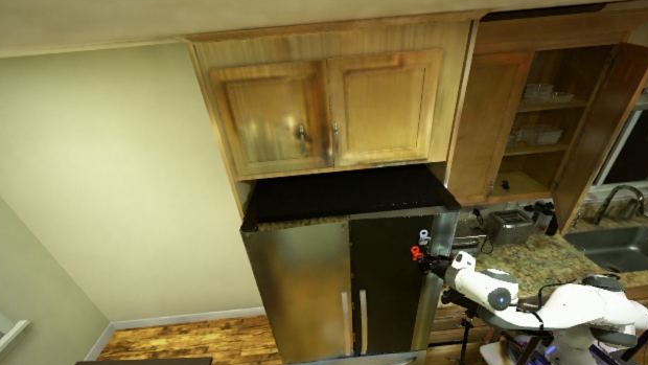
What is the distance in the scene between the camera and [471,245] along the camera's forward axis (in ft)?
5.87

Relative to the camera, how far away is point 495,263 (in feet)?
5.79

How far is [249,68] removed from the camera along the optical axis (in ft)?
2.83

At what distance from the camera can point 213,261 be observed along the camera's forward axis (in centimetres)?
214.6

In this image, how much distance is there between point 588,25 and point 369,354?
79.70 inches

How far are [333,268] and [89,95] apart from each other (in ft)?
5.54

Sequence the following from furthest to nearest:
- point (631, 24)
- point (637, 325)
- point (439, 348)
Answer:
point (439, 348), point (631, 24), point (637, 325)

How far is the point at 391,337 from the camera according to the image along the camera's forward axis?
143.9 cm

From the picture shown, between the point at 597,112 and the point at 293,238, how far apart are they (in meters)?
1.61

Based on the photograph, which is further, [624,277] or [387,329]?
[624,277]

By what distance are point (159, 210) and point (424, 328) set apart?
6.413 feet

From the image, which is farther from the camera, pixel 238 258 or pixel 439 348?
pixel 238 258

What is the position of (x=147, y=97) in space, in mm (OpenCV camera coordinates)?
(-1036, -498, 1461)

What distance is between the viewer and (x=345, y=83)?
0.91 metres

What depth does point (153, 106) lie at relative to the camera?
1486mm

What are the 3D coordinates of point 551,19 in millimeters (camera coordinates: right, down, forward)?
(972, -699, 1050)

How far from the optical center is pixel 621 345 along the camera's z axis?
76.9 cm
